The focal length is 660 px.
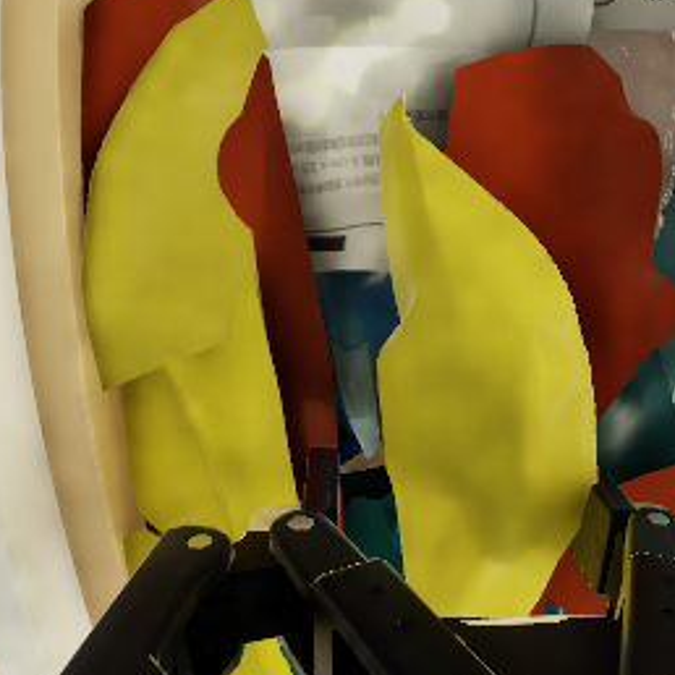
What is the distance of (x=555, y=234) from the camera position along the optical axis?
0.157m

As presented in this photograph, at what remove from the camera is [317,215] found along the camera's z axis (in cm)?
17.4

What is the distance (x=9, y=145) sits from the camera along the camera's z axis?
145mm

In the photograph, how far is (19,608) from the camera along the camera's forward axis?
0.142 metres

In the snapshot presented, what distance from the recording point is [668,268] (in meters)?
0.188

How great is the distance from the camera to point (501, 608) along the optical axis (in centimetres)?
15.8

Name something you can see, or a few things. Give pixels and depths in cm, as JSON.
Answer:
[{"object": "yellow strip", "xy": [464, 307], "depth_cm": 13.3}]

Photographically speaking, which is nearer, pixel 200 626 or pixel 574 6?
pixel 200 626

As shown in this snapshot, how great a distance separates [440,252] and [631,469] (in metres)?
0.108

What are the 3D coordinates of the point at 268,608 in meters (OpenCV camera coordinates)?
(-0.013, 0.049, 0.113)

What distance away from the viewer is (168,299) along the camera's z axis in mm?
164

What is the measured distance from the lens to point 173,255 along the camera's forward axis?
16.2 cm

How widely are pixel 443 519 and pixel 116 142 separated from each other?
0.404 feet

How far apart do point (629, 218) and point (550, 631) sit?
109 mm

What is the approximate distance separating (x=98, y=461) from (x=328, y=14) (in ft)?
0.422

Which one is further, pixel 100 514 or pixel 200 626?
pixel 100 514

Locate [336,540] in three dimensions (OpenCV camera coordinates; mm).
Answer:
(0, 36, 112)
